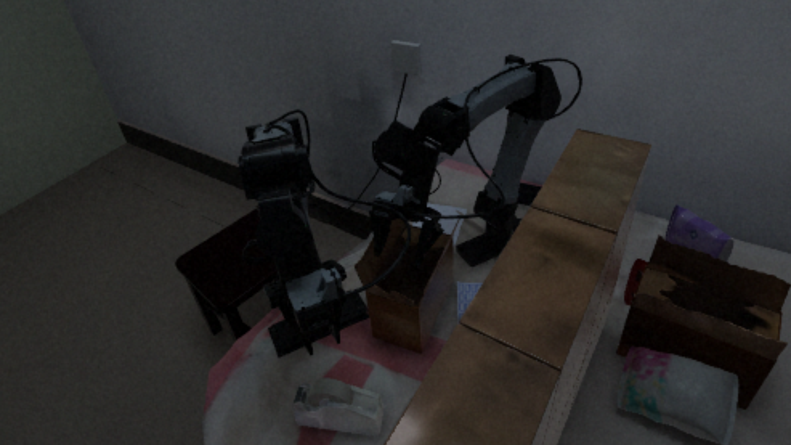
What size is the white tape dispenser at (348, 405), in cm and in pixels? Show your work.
Actual span ~ 15.5 cm
Opposite edges: (295, 398), (383, 411)
Apparent span = sqrt((383 - 295)**2 + (411 - 398)**2) = 89 px
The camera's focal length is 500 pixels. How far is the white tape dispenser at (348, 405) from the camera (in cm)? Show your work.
Depth = focal length * actual span / apparent span = 500 * 15.5 / 89 = 87.1 cm
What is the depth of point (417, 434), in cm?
44.5
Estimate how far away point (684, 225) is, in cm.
106.3
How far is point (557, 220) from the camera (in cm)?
63.9
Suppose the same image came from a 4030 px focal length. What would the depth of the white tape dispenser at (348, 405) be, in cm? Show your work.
Depth = focal length * actual span / apparent span = 4030 * 15.5 / 89 = 701.9 cm
